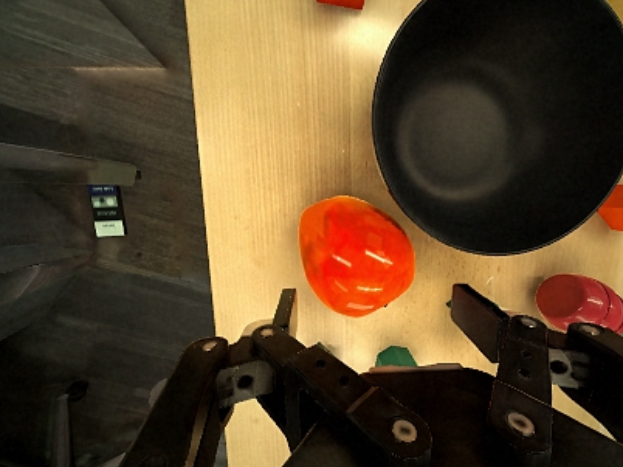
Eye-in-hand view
Hey, how wide's the fruit in cm? Return JSON. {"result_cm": 7.2}
How much distance separates the camera from the black bowl in cm? Return JSON. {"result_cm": 21.5}
